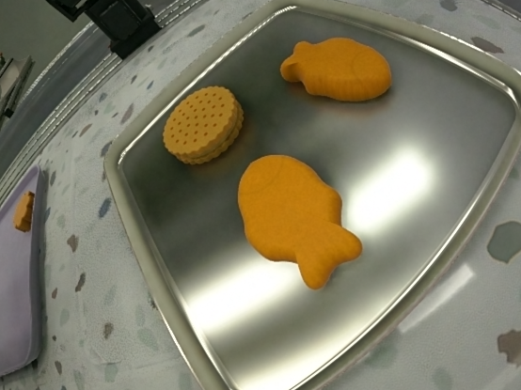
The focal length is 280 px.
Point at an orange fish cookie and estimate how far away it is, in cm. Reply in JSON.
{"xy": [310, 235], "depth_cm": 8.7}
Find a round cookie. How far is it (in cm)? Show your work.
Position in the image: (205, 127)
Edge pixels: (174, 154), (233, 95)
Apparent span = sqrt((233 - 174)^2 + (154 - 95)^2) = 83 px
Real span ≈ 4.3 cm
Distance = focal length * real span / apparent span = 280 * 4.3 / 83 = 14.5 cm
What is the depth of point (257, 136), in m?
0.136
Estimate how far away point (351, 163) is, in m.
0.106
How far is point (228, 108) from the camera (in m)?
0.137
